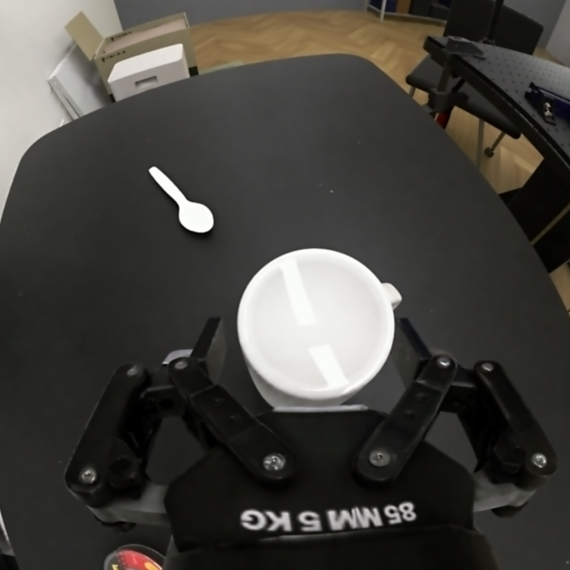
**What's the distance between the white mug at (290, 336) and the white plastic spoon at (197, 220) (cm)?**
22 centimetres

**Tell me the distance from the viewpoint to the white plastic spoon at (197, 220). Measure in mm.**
307 millimetres

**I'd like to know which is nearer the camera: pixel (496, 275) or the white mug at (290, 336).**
The white mug at (290, 336)

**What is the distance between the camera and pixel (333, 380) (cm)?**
12 centimetres

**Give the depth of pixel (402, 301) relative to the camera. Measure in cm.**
27 centimetres

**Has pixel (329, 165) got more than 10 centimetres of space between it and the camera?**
Yes

